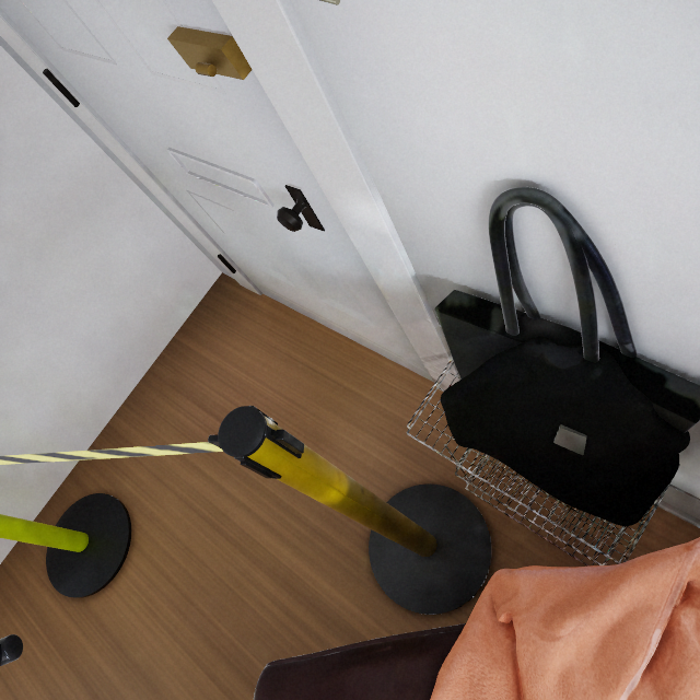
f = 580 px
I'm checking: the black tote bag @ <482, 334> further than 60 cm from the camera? Yes
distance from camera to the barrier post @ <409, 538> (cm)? 132.5 cm
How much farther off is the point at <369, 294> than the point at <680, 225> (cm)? 82.7 cm
